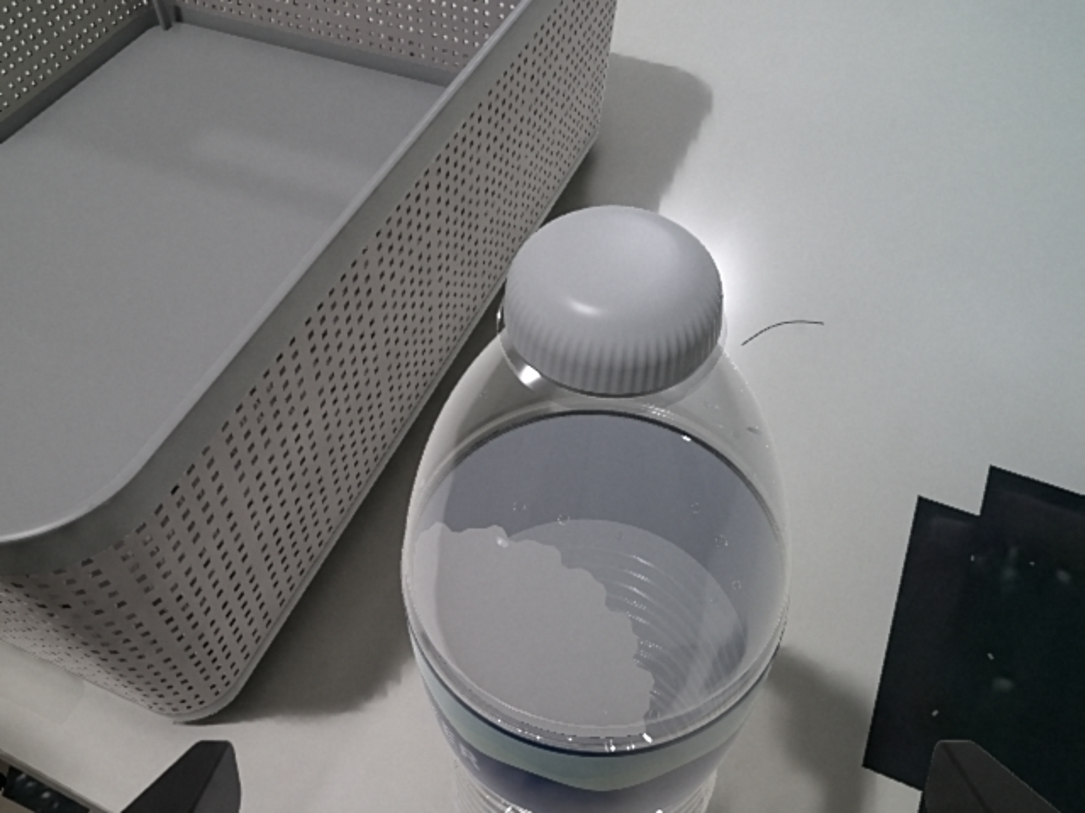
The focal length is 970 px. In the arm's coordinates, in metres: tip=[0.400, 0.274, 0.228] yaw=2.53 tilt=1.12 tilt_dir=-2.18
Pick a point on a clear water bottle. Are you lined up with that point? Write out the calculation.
Clear water bottle: at (536, 569)
Going straight down, the gripper lands: below the picture
Offset right in the picture ≈ -0.006 m
Offset up in the picture ≈ 0.022 m
Picture right, in the arm's axes = (cos(yaw), sin(yaw)) = (cos(2.53), sin(2.53)) = (-0.819, 0.574)
Picture up, in the arm's axes = (-sin(yaw), cos(yaw)) = (-0.574, -0.819)
Move = offset right * picture right + offset up * picture up = -0.006 * (-0.819, 0.574) + 0.022 * (-0.574, -0.819) = (-0.008, -0.021) m
Target = tip + move = (0.400, 0.274) + (-0.008, -0.021) = (0.392, 0.253) m
Length of the move = sqrt((-0.008)^2 + (-0.021)^2) = 0.022 m
Lined up (within 0.02 m)? 0.022 >= 0.02, so no
